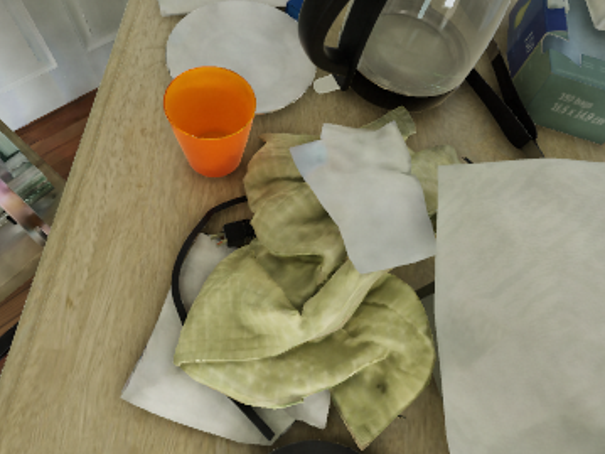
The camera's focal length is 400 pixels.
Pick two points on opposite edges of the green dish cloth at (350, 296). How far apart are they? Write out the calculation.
True span ~ 17.1 cm
Endpoints: (234, 250), (429, 328)
Apparent span = sqrt((429 - 234)**2 + (328 - 250)**2) = 210 px
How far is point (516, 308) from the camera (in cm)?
18.6
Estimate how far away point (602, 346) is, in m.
0.167
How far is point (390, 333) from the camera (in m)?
0.291
